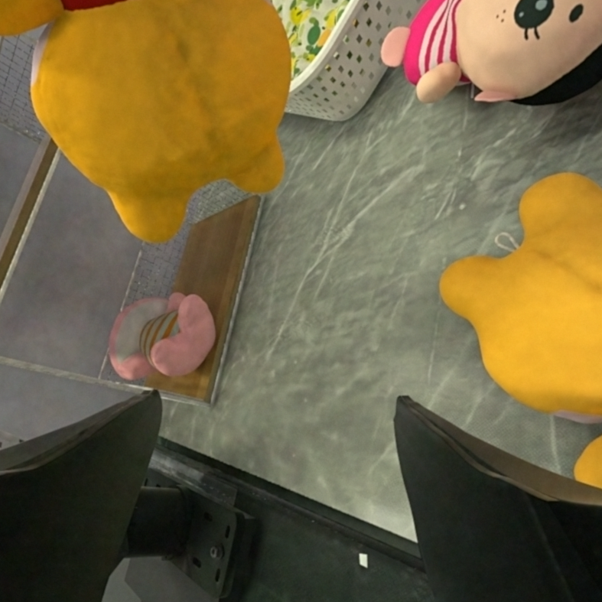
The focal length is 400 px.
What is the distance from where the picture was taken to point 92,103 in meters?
0.160

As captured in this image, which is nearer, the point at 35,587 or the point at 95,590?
the point at 35,587

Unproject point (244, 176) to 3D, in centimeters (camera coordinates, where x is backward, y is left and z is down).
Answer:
(-22.4, 3.2, -6.8)

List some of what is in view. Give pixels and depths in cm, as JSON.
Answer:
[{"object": "yellow stuffed toy", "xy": [196, 97], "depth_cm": 16.5}, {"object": "white plastic basket", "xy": [353, 100], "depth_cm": 46.6}, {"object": "pink stuffed toy", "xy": [182, 331], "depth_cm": 47.3}]

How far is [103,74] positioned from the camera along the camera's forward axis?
0.155 metres

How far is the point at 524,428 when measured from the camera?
0.243m

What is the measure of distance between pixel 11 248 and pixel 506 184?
0.427 metres

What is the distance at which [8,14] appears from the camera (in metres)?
0.149

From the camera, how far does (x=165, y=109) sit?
161 millimetres

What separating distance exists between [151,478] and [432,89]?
0.496 m

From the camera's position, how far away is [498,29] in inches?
10.32

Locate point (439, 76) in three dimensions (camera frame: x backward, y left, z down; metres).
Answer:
(-0.319, -0.106, -0.171)

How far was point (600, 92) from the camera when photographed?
288 mm

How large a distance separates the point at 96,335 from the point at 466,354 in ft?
1.859

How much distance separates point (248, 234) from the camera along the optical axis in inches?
21.75

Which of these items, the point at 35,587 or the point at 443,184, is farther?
the point at 443,184

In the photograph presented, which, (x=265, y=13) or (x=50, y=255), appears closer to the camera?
(x=265, y=13)

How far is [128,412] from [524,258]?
185 millimetres
